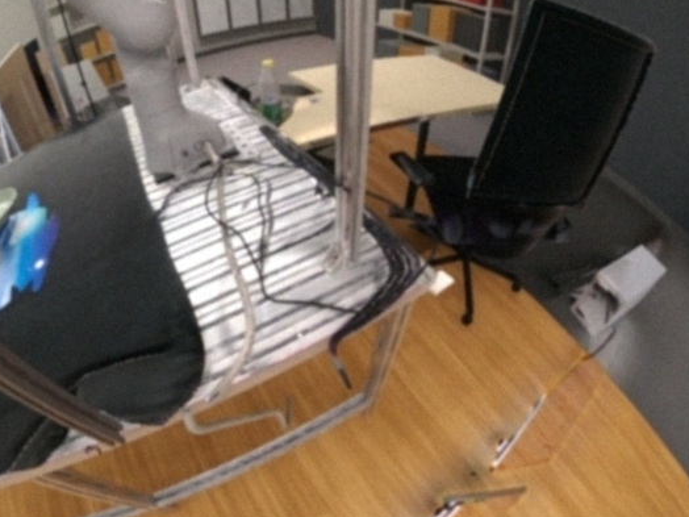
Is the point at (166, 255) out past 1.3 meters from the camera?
Nope
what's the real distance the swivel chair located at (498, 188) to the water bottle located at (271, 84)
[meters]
0.734
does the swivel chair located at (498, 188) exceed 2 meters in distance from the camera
Nope
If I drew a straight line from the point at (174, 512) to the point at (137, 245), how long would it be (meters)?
0.875
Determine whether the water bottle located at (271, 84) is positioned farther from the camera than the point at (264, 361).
Yep
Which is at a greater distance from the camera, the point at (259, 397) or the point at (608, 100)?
point at (259, 397)
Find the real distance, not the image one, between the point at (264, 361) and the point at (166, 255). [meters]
0.277
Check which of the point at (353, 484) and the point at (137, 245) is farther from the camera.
point at (353, 484)
